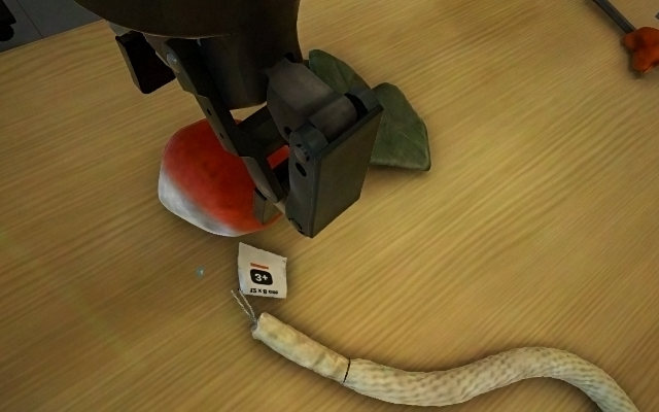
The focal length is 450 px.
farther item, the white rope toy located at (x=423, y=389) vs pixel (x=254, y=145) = white rope toy located at (x=423, y=389)
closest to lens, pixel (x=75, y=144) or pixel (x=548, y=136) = pixel (x=75, y=144)
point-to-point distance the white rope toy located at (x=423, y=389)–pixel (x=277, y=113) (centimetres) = 19
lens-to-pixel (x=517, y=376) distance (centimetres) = 27
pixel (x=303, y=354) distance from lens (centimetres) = 25
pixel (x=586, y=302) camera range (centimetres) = 31
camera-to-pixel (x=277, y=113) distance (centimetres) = 13
